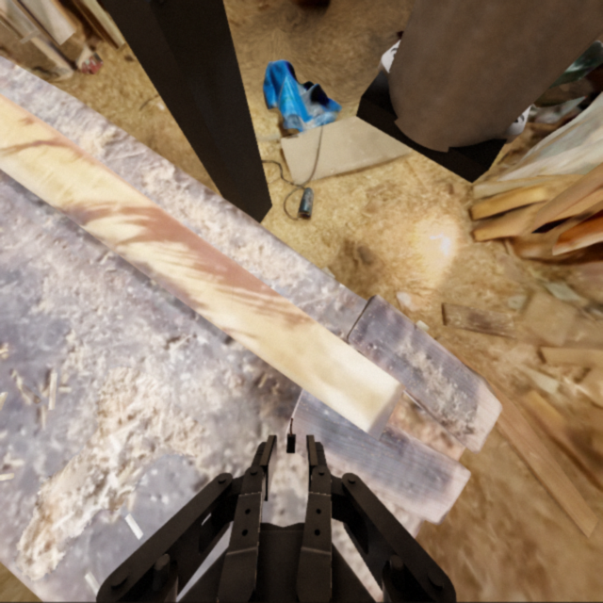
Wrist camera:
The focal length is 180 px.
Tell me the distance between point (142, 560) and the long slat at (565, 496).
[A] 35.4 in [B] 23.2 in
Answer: A
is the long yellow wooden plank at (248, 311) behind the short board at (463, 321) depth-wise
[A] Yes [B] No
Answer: B
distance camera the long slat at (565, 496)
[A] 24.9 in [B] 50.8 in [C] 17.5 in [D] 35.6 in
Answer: C
